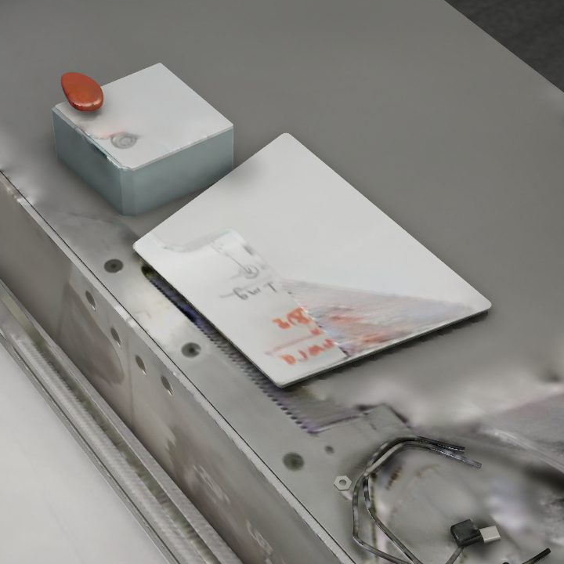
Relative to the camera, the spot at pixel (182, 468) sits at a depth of 134 centimetres.
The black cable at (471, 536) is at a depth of 114 centimetres.
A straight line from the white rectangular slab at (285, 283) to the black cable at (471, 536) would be 28 centimetres long.
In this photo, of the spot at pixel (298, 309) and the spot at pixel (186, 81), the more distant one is the spot at pixel (186, 81).
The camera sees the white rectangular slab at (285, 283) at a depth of 130 centimetres.
